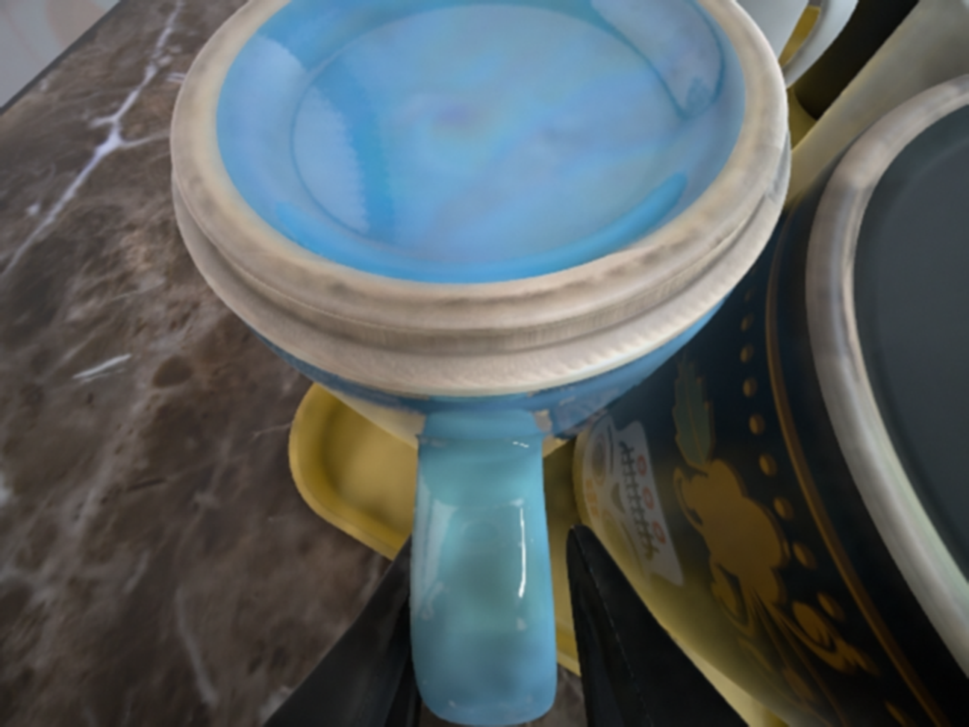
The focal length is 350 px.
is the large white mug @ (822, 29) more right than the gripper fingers yes
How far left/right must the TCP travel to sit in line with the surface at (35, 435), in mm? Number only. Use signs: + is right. -203
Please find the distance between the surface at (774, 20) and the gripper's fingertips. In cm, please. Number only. 15.5
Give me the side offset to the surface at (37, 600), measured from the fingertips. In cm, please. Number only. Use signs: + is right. -17.2
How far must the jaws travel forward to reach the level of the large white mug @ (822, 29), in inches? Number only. 4.2
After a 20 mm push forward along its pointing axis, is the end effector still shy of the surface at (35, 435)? yes
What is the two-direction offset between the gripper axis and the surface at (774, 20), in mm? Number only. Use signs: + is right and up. 68, 129
